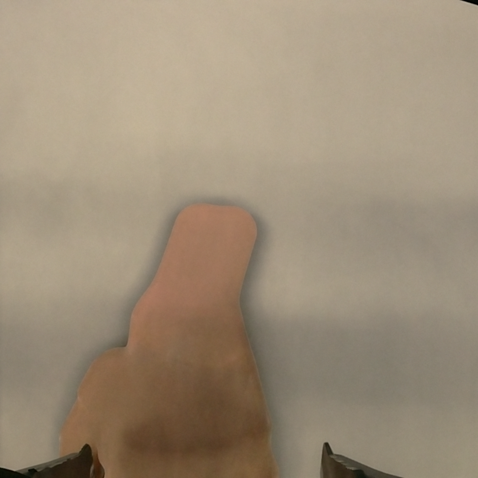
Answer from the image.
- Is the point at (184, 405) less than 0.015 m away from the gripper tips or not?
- no
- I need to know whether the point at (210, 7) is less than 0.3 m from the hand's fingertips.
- yes
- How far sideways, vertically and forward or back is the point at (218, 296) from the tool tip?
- right: 0.00 m / up: 0.03 m / forward: 0.05 m
